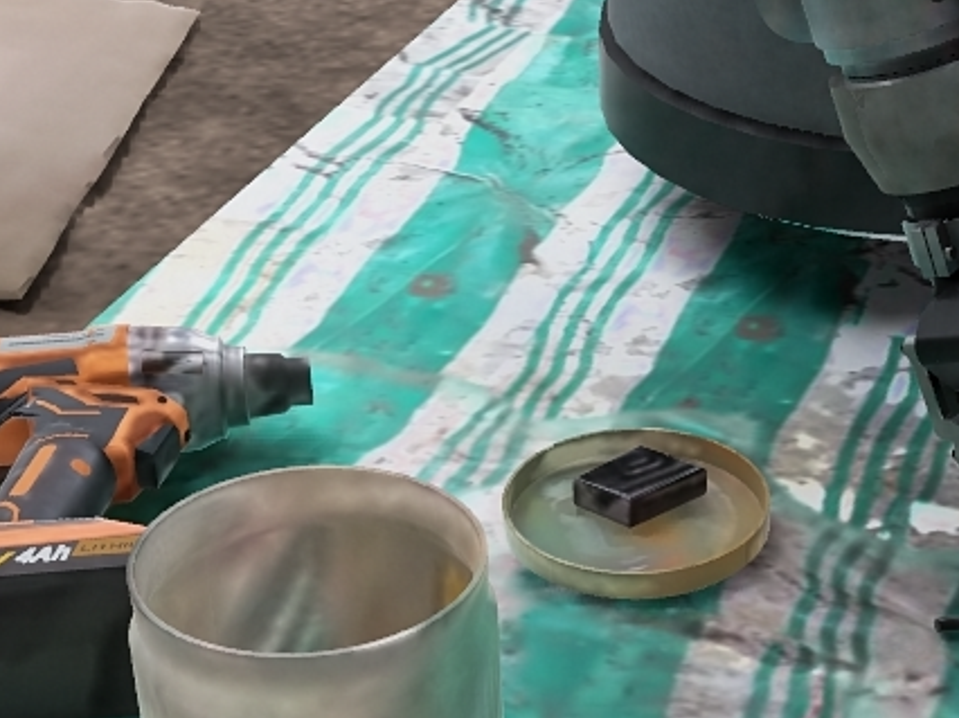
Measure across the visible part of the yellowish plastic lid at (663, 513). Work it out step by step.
True size: about 11.1 cm
Edges: (502, 513), (769, 513)
Size in pixels = 769 - 502 = 267 px
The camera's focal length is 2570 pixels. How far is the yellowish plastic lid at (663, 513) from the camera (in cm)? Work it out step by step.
Distance from the camera = focal length * true size / size in pixels = 2570 * 11.1 / 267 = 106.8 cm
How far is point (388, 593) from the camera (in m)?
0.89
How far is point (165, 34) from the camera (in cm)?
145.6
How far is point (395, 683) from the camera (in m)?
0.79
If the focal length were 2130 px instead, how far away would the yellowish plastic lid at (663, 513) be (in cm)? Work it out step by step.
Distance from the camera = focal length * true size / size in pixels = 2130 * 11.1 / 267 = 88.6 cm
